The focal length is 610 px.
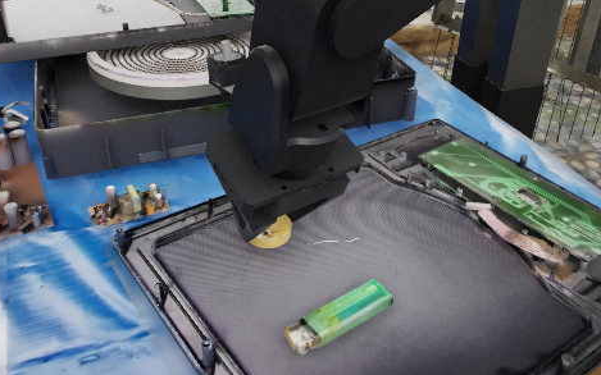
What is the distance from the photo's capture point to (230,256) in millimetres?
509

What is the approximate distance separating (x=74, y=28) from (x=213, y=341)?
1.549 ft

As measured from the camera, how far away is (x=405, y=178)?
0.60 m

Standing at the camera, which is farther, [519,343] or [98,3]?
[98,3]

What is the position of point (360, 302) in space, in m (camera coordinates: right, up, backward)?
(0.044, -0.084, -0.449)

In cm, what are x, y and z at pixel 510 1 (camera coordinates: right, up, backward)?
(30.6, 27.0, -86.4)

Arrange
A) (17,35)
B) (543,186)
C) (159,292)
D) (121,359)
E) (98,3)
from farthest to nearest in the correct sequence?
(98,3) > (17,35) > (543,186) > (159,292) > (121,359)

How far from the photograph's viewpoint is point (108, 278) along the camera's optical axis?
1.620 ft

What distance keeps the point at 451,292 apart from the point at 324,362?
0.12 meters

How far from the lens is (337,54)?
0.34 m

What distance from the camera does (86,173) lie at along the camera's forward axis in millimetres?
595

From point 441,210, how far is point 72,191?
350 millimetres

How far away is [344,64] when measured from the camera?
0.34 m

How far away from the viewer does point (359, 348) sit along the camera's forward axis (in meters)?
0.43

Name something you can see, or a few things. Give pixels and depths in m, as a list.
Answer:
- small brown circuit board [136, 205]: 0.551 m
- green lighter [350, 312]: 0.441 m

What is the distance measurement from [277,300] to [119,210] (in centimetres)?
18.2

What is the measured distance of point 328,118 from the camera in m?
0.40
